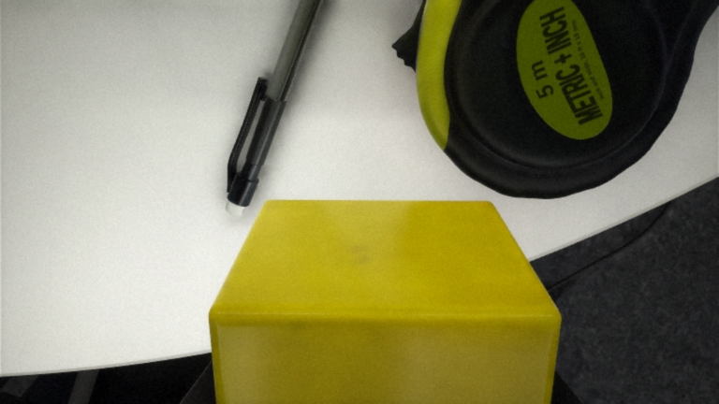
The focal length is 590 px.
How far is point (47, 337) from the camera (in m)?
0.229
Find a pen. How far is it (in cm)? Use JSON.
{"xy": [246, 182], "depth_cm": 19.9}
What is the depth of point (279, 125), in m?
0.201
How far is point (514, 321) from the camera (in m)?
0.081
